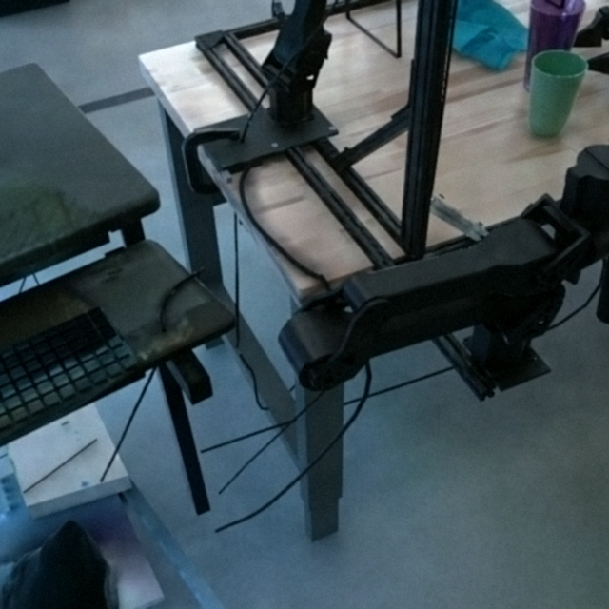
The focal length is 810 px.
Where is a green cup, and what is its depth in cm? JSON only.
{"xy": [546, 88], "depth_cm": 127.7}
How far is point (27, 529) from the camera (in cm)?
165.6
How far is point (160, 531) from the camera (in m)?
1.638
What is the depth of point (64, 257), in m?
1.110
